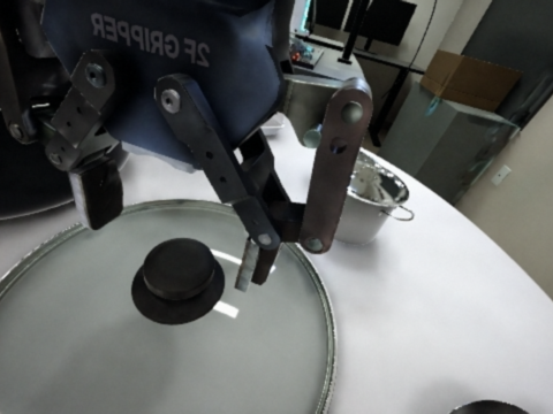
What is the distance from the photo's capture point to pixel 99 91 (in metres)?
0.08

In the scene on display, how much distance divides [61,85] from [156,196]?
18.8 centimetres

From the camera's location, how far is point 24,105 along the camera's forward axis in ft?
0.33

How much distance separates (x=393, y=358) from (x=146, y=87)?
24.3cm

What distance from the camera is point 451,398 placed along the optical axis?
19.1 centimetres

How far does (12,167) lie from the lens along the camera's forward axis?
0.18 meters

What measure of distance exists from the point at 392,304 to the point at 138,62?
0.27 meters

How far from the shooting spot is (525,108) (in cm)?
139.3

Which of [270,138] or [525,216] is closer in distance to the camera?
[270,138]

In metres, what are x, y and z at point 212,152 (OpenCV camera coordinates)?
(-0.021, -0.018, 0.081)

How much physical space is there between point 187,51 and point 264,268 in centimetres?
8.9

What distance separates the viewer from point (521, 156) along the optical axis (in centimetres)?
134.6

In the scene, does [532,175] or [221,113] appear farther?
[532,175]

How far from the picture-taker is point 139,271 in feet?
0.57

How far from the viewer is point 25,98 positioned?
10.0 centimetres

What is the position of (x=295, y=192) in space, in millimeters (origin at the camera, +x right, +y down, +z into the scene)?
(26, -20, 359)

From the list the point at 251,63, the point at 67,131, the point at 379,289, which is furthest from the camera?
the point at 379,289
